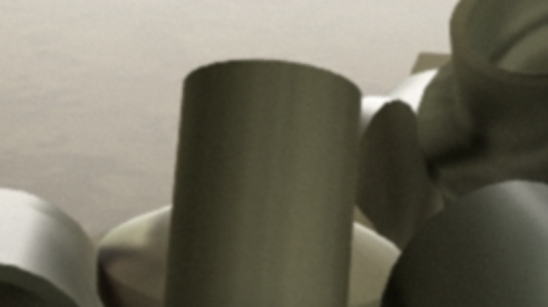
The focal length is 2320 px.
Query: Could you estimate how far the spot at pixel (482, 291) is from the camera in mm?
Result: 313 mm
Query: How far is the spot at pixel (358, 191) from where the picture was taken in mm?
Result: 429 mm
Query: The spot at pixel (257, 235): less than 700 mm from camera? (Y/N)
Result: Y
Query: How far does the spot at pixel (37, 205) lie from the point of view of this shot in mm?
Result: 389 mm
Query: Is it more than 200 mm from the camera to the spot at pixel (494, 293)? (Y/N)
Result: Y
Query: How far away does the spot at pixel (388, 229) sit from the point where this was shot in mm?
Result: 434 mm
